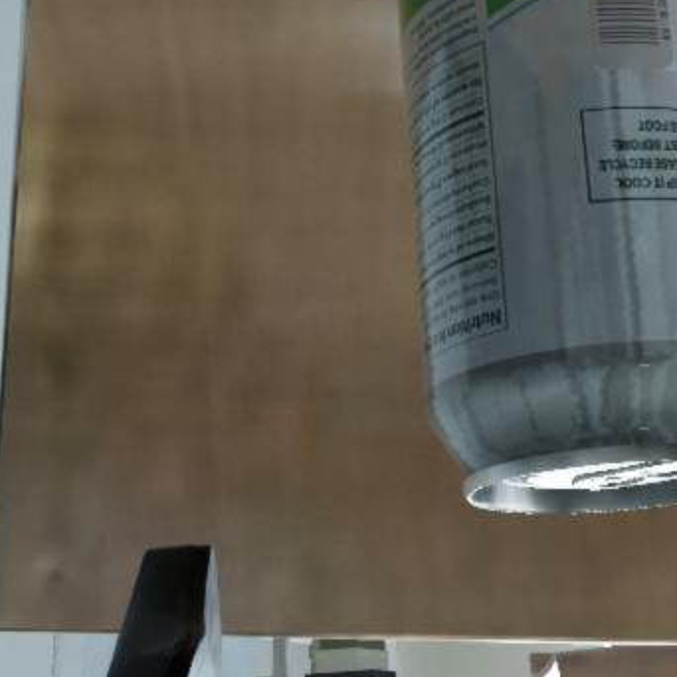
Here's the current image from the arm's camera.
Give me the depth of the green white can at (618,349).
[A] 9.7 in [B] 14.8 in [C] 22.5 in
[A] 9.7 in
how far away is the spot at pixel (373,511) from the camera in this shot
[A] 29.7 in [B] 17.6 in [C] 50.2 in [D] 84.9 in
[B] 17.6 in
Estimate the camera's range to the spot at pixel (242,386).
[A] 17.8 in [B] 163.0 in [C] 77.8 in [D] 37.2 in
[A] 17.8 in
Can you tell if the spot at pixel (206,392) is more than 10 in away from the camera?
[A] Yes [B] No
[A] Yes
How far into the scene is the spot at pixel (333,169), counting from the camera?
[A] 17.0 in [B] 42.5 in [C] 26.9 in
[A] 17.0 in
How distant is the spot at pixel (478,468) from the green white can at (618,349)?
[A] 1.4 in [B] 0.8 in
[A] 1.4 in
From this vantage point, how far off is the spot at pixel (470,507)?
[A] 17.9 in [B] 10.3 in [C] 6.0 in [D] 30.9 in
[A] 17.9 in
